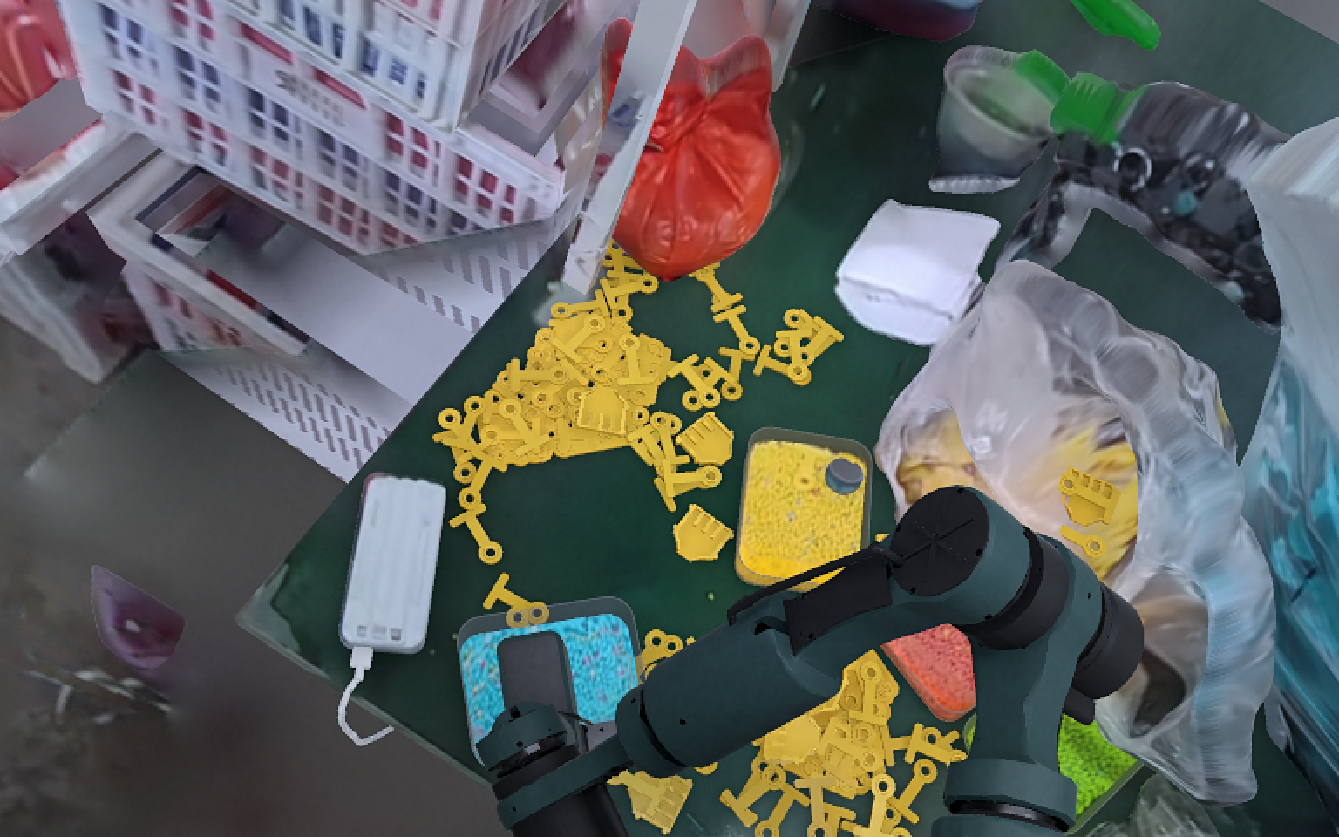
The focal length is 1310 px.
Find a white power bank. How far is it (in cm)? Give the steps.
Position in the image: (414, 515)
Edges: (379, 651), (404, 474)
Span in the image = √((404 − 379)² + (651 − 474)²) = 179 px
True span ≈ 15.5 cm
Distance from the camera = focal length × true span / span in the image = 1310 × 15.5 / 179 = 113.4 cm
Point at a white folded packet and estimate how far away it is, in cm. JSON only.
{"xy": [903, 274], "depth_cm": 132.4}
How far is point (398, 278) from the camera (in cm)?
165.6
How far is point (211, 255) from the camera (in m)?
2.032
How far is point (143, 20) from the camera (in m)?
1.402
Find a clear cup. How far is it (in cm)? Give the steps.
Position in the image: (985, 102)
Edges: (992, 191), (1009, 52)
Span in the image = √((1009 − 992)² + (191 − 52)²) = 140 px
True span ≈ 14.9 cm
Distance from the camera = focal length × true span / span in the image = 1310 × 14.9 / 140 = 139.4 cm
